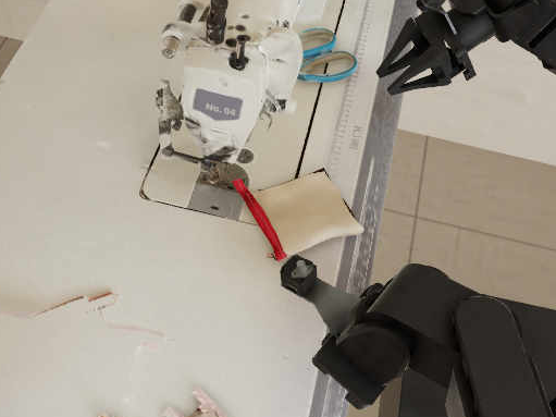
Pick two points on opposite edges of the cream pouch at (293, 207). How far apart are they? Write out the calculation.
True span ≈ 11.6 cm
Opposite edges: (255, 220), (339, 192)
Span in pixels = √((339 − 255)² + (220 − 192)²) = 89 px
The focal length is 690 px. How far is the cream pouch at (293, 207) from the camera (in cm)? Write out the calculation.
Distance = focal length × true span / span in pixels = 690 × 11.6 / 89 = 89.9 cm
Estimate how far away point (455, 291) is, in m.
0.532
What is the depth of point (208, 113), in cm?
71.6
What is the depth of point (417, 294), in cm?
53.4
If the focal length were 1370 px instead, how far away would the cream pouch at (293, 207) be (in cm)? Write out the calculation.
Distance = focal length × true span / span in pixels = 1370 × 11.6 / 89 = 178.6 cm
